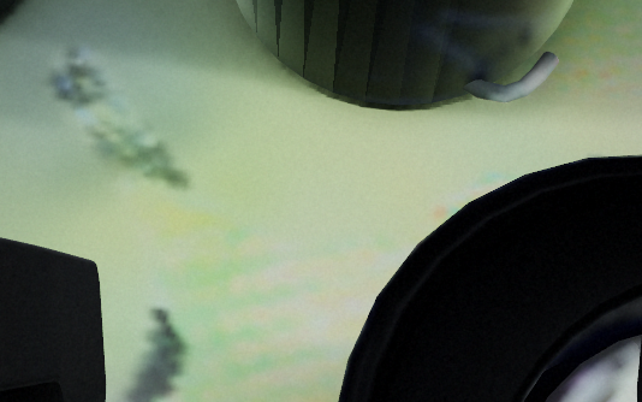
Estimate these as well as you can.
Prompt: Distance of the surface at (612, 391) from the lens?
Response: It's 12.7 cm away.

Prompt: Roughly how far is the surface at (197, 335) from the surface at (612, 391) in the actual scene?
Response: Roughly 12.1 cm in a straight line.

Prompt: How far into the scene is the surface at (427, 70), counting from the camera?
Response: The camera is 23.3 cm from the surface at (427, 70).

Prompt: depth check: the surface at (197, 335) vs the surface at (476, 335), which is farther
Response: The surface at (197, 335) is more distant.

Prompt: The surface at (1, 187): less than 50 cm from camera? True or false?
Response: true

